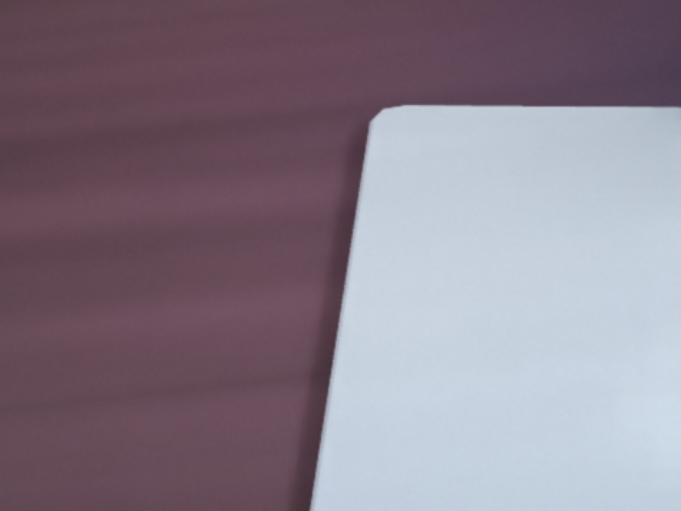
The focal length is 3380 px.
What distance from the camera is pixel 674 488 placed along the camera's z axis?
0.507 meters

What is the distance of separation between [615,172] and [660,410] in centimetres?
8.0

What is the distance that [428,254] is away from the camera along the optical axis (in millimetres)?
572

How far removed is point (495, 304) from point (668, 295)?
2.9cm

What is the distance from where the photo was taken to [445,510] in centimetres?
50.3

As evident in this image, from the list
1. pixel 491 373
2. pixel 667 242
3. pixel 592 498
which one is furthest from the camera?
pixel 667 242

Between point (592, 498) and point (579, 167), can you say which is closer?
point (592, 498)

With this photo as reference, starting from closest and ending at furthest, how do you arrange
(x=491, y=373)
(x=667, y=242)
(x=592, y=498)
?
(x=592, y=498) < (x=491, y=373) < (x=667, y=242)

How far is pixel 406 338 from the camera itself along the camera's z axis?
547 millimetres

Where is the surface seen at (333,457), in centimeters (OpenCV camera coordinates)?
(-0.1, 3.1, 51.7)

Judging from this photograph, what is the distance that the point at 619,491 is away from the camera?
0.506m

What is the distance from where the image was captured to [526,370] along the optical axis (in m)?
0.538

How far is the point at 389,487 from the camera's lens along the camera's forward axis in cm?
50.9

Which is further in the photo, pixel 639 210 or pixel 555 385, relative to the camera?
pixel 639 210

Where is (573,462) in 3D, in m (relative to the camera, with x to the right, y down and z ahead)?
(0.035, 0.031, 0.514)

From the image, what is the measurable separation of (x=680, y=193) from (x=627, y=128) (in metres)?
0.026

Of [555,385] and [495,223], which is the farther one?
[495,223]

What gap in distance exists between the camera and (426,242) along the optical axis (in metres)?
0.575

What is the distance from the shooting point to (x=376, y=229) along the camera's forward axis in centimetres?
58.0

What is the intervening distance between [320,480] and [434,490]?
17 mm

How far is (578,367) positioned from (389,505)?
49mm

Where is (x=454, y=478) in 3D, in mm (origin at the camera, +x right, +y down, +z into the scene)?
(17, 34, 511)

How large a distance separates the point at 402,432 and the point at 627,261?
0.212 feet
